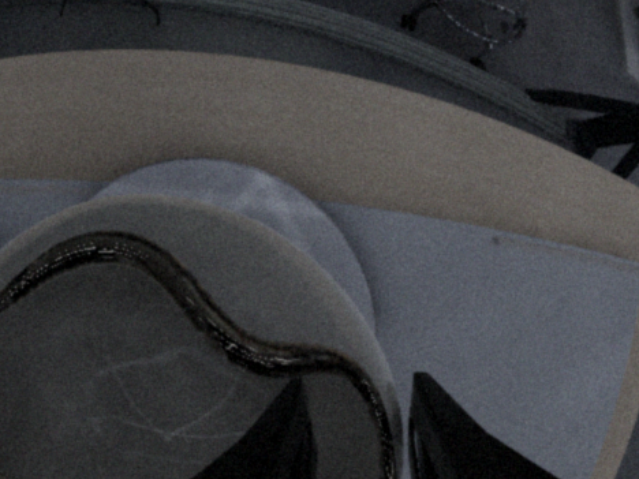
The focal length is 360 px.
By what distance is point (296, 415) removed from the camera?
0.074m

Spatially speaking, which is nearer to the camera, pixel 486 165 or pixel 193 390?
pixel 193 390

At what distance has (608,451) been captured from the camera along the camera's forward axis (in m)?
0.270

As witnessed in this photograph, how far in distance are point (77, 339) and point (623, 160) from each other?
4.073 feet

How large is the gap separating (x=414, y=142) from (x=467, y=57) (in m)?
0.923

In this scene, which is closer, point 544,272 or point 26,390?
point 26,390

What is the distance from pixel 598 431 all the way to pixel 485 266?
23.2 centimetres

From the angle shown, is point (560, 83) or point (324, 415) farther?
point (560, 83)

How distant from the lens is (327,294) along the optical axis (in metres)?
0.073

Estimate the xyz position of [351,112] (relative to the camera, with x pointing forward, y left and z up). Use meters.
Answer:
(0.197, -0.017, 0.072)

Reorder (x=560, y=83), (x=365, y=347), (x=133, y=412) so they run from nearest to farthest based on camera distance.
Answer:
(x=365, y=347)
(x=133, y=412)
(x=560, y=83)

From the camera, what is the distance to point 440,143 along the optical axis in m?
0.210

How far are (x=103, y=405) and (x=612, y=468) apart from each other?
52.2 cm

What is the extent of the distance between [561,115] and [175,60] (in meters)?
1.255

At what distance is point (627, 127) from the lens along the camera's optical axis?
756mm

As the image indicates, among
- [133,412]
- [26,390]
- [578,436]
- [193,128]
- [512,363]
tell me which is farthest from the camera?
[578,436]

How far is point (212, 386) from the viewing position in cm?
14.4

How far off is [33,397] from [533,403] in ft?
0.949

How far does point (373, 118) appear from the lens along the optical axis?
7.89 inches

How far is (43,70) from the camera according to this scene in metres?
0.157

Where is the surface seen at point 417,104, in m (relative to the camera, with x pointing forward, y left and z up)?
(0.206, -0.057, 0.084)

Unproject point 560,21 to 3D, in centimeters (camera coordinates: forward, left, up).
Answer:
(100.8, -88.1, 88.1)

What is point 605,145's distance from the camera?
2.975 feet
